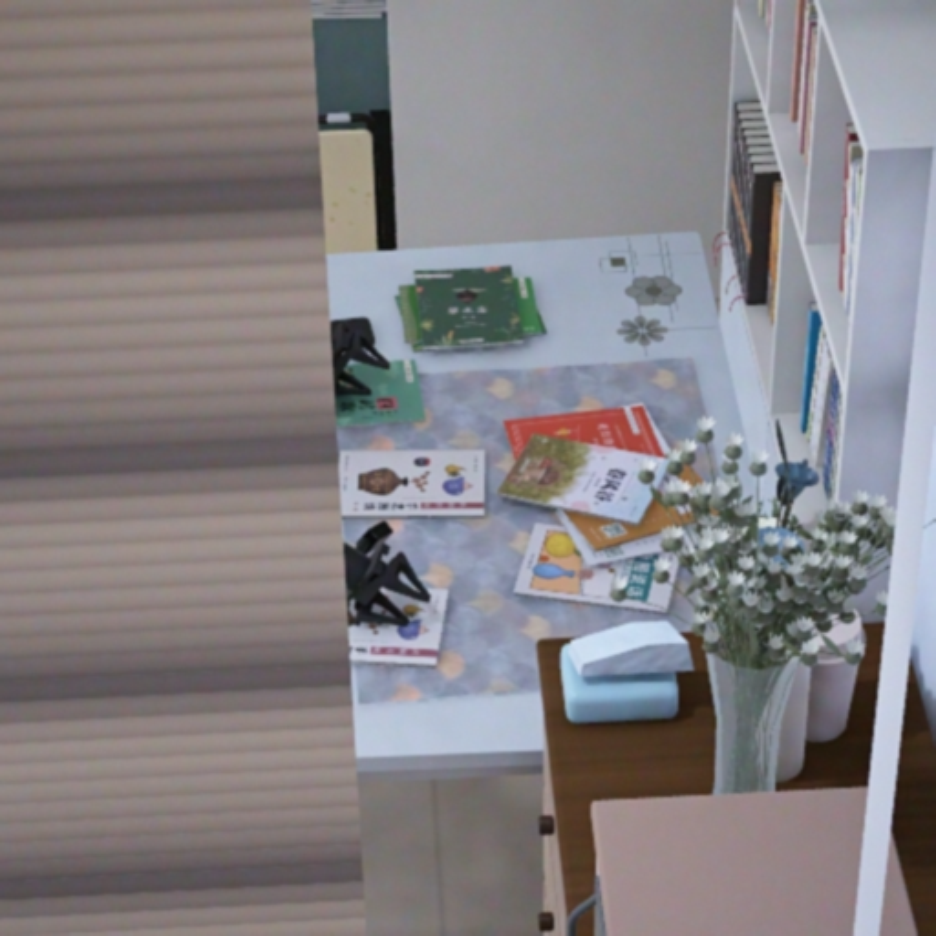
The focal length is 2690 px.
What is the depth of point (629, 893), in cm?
281.9
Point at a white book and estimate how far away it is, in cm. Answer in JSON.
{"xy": [454, 479], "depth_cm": 419.0}
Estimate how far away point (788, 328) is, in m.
3.91
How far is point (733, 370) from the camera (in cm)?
437.7
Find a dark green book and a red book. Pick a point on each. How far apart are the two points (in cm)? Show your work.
Dark green book: pixel (474, 308), depth ≈ 455.3 cm
Red book: pixel (615, 434), depth ≈ 426.3 cm
Difference across the image ≈ 31.1 cm
Depth difference = 455.3 − 426.3 = 29.0 cm
Distance = √(difference across the image² + depth difference²) = √(31.1² + 29.0²) = 42.5 cm
